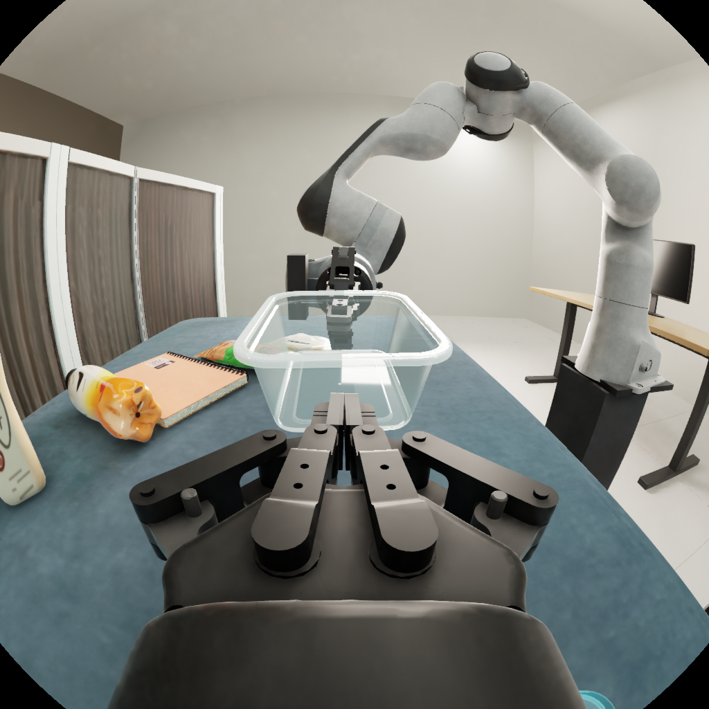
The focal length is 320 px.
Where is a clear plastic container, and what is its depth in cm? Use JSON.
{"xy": [325, 329], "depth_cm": 27.2}
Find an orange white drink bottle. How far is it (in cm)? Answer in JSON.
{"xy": [129, 402], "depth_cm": 24.8}
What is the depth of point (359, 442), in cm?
10.6
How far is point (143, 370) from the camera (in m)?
0.42
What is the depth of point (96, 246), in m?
0.47
